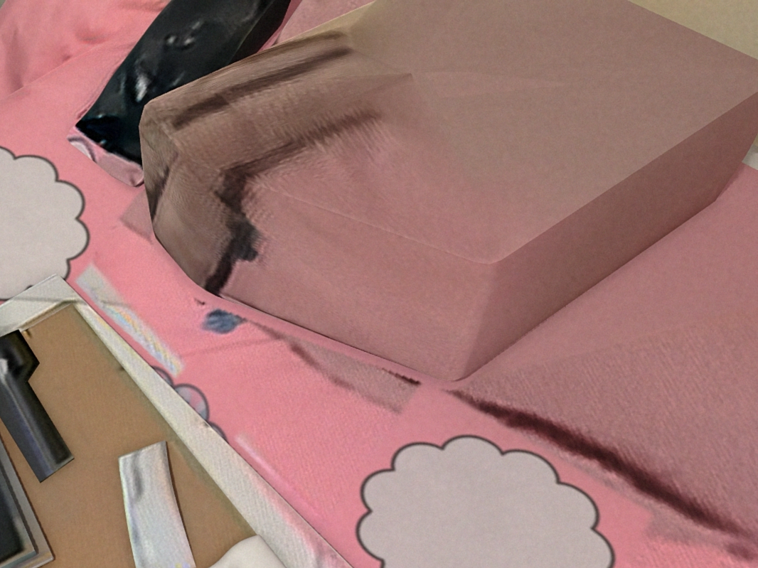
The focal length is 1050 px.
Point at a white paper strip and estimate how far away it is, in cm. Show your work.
Pixel: (146, 480)
Edges: (125, 517), (176, 504)
Span in pixels = √((176 - 125)² + (517 - 504)²) = 53 px
Physical span ≈ 4.4 cm
Distance = focal length × physical span / span in pixels = 1050 × 4.4 / 53 = 87.2 cm
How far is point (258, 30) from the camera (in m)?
1.136
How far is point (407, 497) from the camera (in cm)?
93.7
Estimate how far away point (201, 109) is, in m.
0.887
